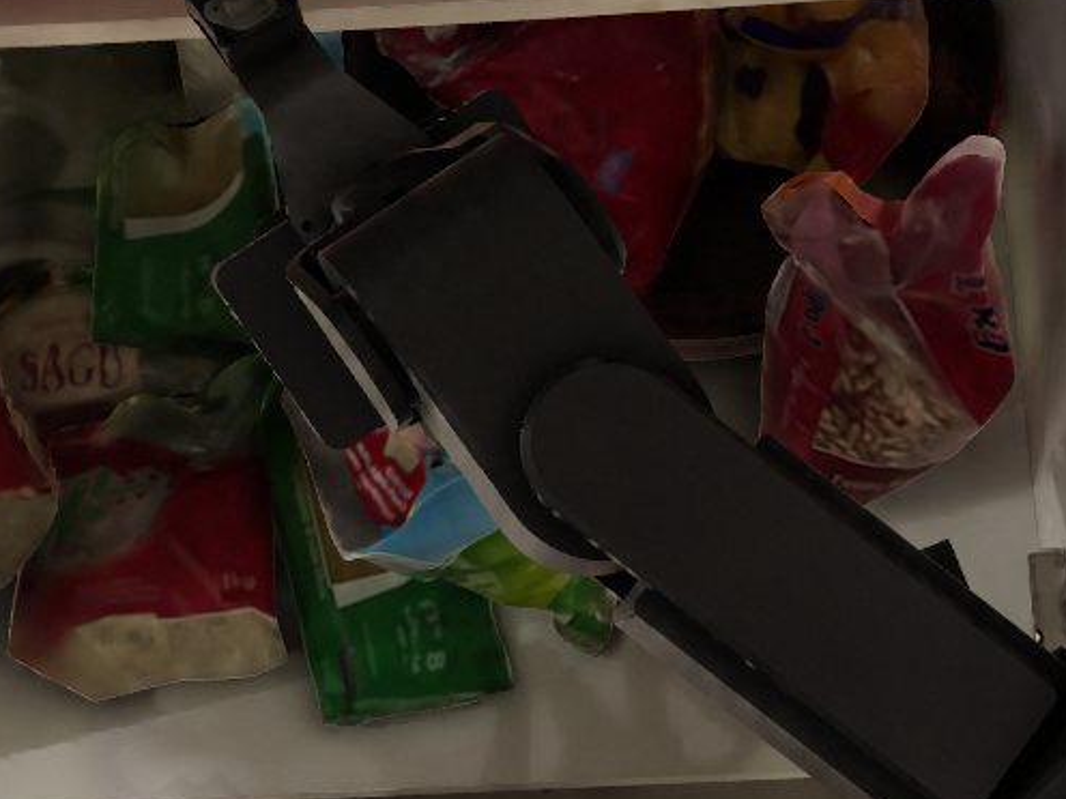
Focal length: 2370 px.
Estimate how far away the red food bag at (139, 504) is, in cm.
105.9
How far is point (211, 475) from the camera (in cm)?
105.7
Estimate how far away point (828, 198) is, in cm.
95.3
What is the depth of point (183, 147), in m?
1.08
